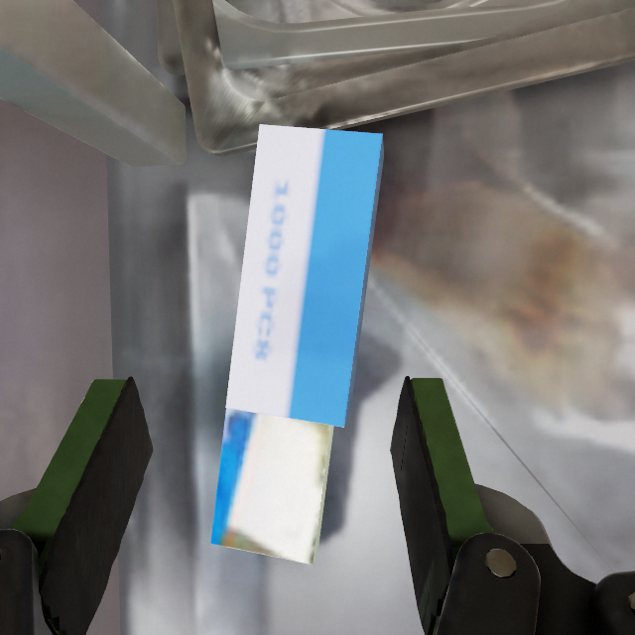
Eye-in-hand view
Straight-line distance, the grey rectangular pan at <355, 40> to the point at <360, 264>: 7.8 centimetres.
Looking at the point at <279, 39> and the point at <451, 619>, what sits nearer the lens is the point at <451, 619>.
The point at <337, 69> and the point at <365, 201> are 5.4 centimetres apart.
